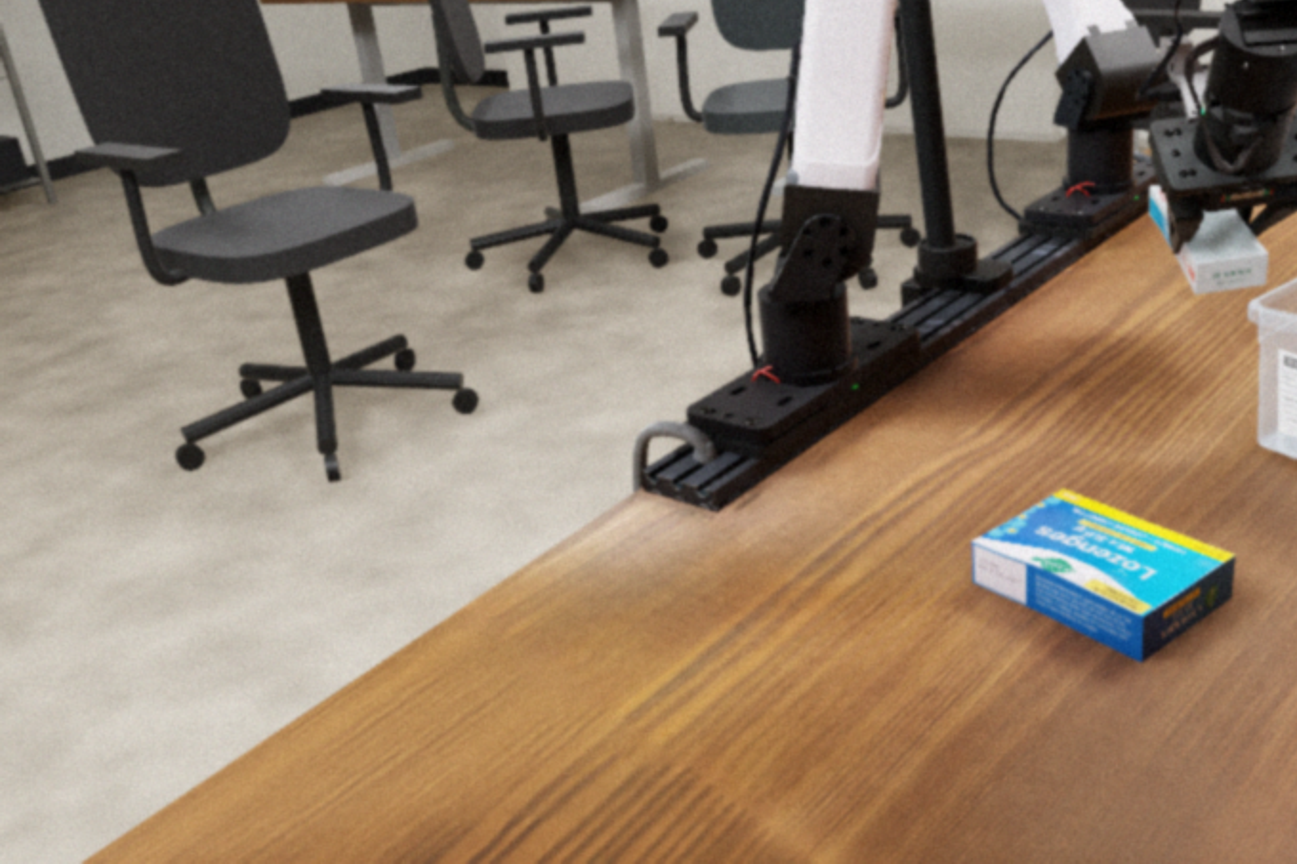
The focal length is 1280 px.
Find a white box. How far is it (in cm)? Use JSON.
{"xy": [1221, 260], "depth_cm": 89.1}
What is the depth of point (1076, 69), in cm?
118.1
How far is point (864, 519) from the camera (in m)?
0.779
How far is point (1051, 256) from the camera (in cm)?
114.6
